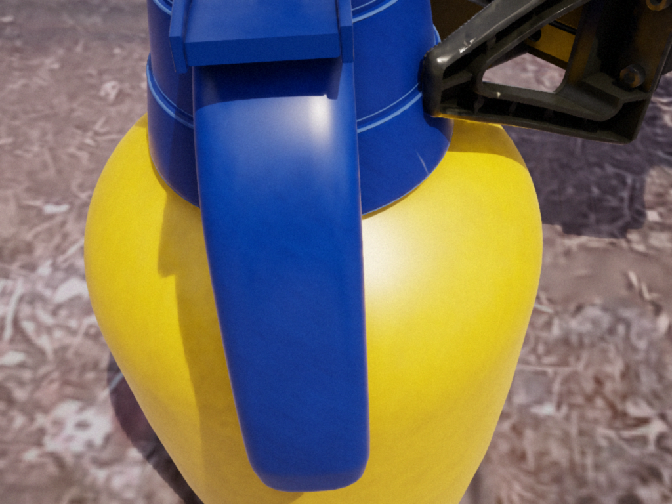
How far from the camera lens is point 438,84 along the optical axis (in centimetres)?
15.5

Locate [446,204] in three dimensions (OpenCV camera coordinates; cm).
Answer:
(2.7, -1.2, 17.5)

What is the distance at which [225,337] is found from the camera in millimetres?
119

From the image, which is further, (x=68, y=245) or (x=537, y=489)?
(x=68, y=245)

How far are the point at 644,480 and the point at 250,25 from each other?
0.981 ft

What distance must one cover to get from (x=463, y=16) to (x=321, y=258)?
0.504ft

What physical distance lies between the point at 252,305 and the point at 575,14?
15.2 cm

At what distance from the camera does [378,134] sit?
154 millimetres

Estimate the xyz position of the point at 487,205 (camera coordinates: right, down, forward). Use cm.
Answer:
(3.8, -1.2, 18.1)

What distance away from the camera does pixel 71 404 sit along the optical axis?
338 mm

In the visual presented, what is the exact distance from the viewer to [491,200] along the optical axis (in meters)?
0.182

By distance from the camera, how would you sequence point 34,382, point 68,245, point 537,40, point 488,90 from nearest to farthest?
point 488,90 < point 537,40 < point 34,382 < point 68,245

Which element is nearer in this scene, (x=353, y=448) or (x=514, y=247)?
(x=353, y=448)

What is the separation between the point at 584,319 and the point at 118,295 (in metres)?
0.273

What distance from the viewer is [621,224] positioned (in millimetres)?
419

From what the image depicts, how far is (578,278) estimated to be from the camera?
394 millimetres

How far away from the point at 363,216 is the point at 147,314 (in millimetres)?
57

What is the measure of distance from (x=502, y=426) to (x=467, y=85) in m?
0.222

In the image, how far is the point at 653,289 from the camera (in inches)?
15.28

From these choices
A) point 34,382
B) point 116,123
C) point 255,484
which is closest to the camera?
point 255,484

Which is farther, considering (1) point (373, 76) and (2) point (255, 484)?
(2) point (255, 484)

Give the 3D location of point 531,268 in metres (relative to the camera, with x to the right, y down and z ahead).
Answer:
(0.052, 0.004, 0.190)

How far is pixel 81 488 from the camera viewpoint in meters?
0.309
